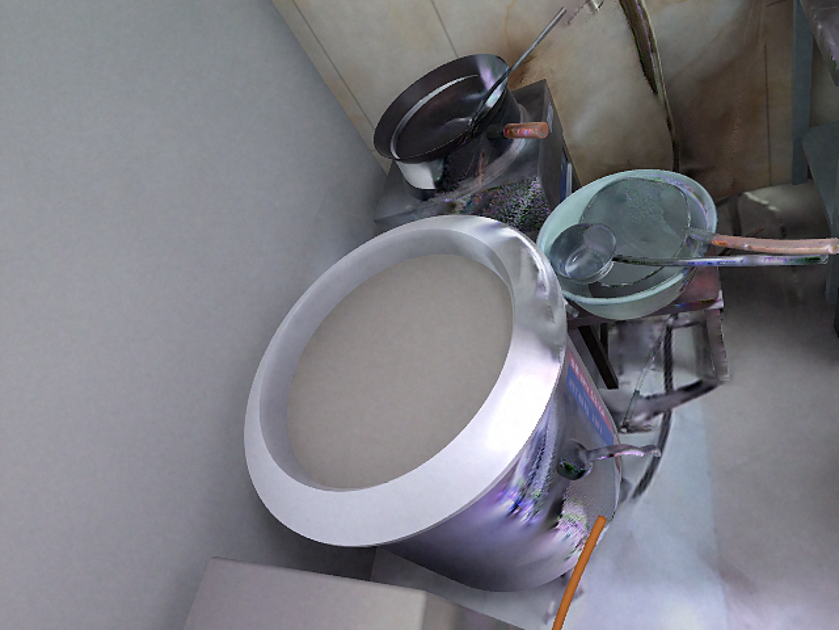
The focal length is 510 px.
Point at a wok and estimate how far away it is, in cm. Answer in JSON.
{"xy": [421, 141], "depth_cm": 147.2}
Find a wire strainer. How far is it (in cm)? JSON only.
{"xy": [632, 210], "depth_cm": 127.4}
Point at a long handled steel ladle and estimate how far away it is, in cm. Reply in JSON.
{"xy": [590, 244], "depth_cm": 129.4}
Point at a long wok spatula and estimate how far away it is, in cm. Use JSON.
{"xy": [530, 50], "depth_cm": 131.1}
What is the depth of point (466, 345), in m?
0.945
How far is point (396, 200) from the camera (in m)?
1.551
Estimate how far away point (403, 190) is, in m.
1.562
